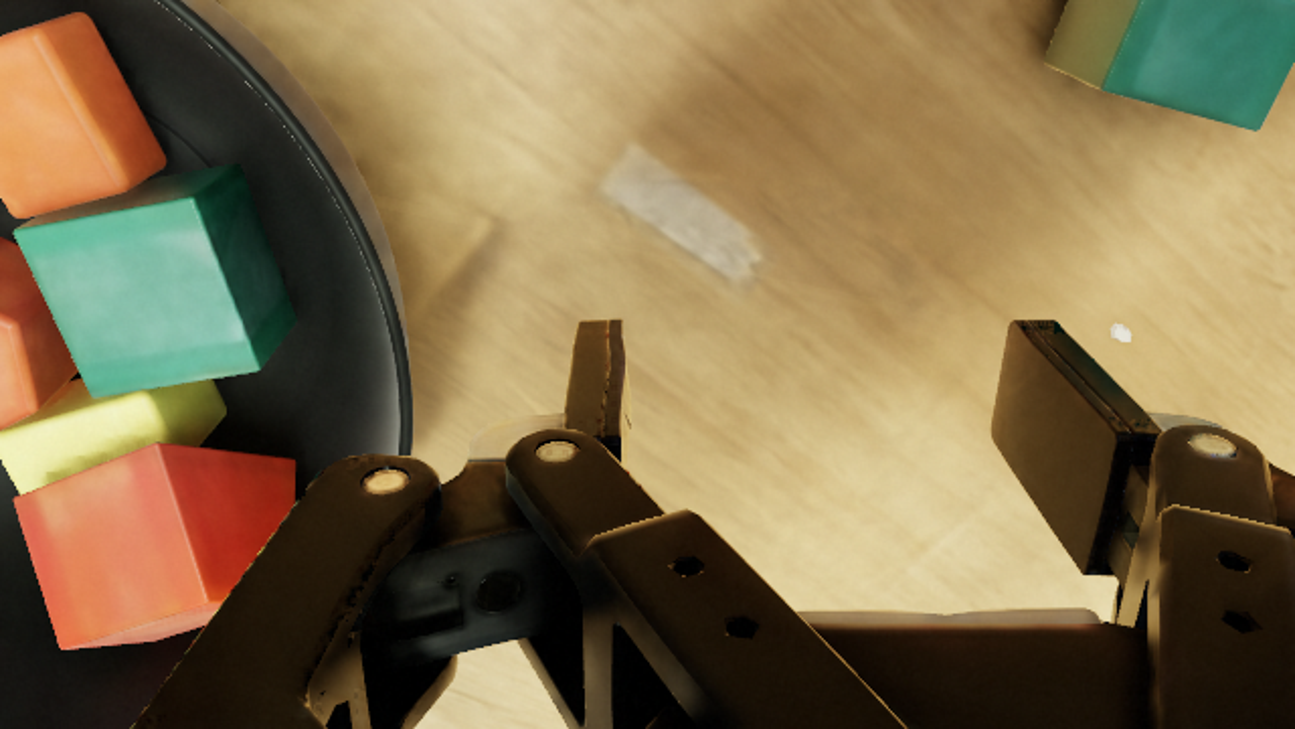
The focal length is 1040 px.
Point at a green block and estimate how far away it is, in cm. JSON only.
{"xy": [197, 292], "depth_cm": 20.8}
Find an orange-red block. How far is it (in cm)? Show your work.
Pixel: (59, 73)
Opposite edges: (39, 24), (89, 200)
Apparent size = √((89 − 39)² + (200 − 24)²) = 183 px
Actual size ≈ 3.4 cm
Depth = focal length × actual size / apparent size = 1040 × 3.4 / 183 = 19.3 cm
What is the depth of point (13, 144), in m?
0.20
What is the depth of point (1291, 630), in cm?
8.5
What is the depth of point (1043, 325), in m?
0.16
